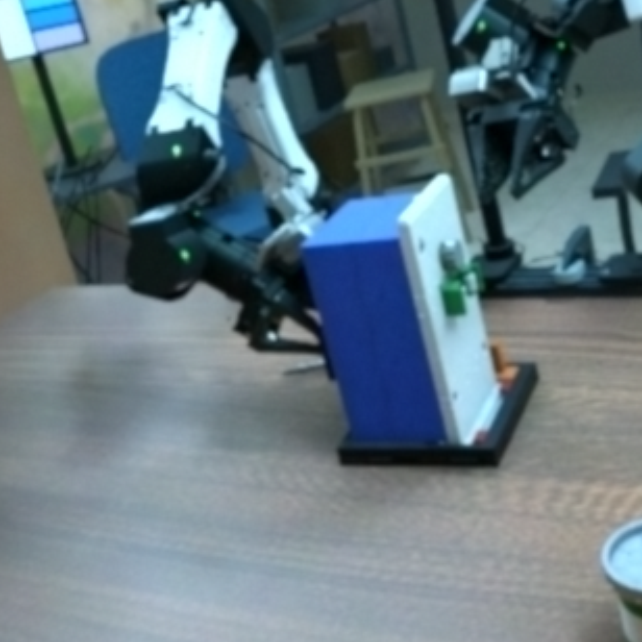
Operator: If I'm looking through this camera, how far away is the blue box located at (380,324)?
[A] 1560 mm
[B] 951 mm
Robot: [B] 951 mm
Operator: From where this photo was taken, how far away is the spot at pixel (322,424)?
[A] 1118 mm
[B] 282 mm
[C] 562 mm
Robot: [A] 1118 mm
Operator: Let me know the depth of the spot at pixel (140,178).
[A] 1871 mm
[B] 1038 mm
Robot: [B] 1038 mm
